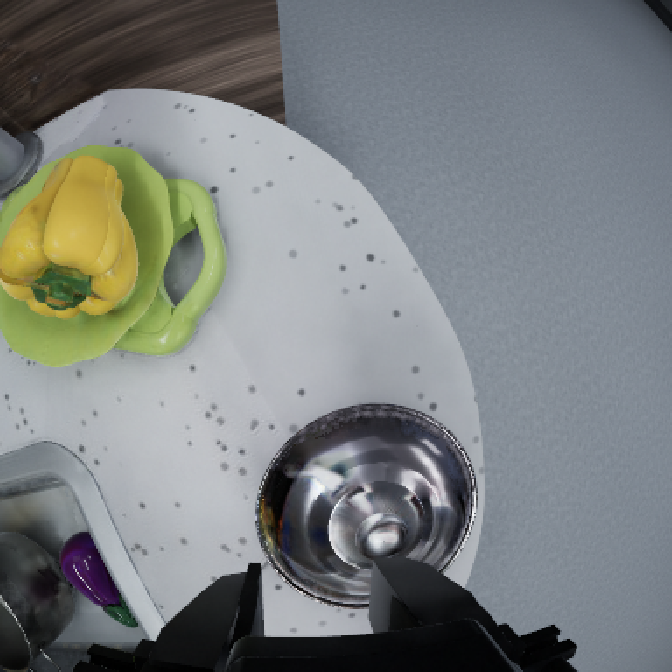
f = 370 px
the silver pot lid at (331, 506) alignment move from the tool axis:
Right: 6 millimeters and up: 17 millimeters
point (345, 235) position wrt fingertips:
Right: 14 millimeters, up: 121 millimeters and forward: 46 millimeters
point (476, 429) offset left or right of the gripper:
Right: 68 millimeters
up-down alignment to point (476, 429), tool frame:
Up: 41 millimeters
wrist cam up-down from the gripper's centerline to point (203, 468):
Up: 27 millimeters
estimated depth of the silver pot lid at (331, 506):
124 millimeters
fingertips to point (476, 429) along approach axis:
46 millimeters
